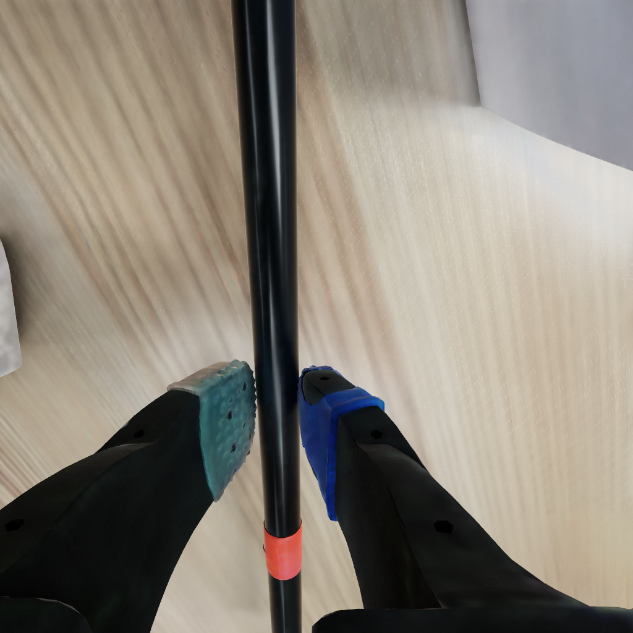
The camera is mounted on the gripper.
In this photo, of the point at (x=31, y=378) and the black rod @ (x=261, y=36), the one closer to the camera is the black rod @ (x=261, y=36).
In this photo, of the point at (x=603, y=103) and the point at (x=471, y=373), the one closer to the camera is the point at (x=603, y=103).
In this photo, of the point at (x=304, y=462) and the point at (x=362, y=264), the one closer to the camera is the point at (x=362, y=264).
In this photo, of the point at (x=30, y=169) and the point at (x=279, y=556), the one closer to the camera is the point at (x=30, y=169).
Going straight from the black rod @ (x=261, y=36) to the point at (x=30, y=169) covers 80 millimetres.
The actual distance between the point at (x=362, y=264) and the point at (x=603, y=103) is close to 80 millimetres.
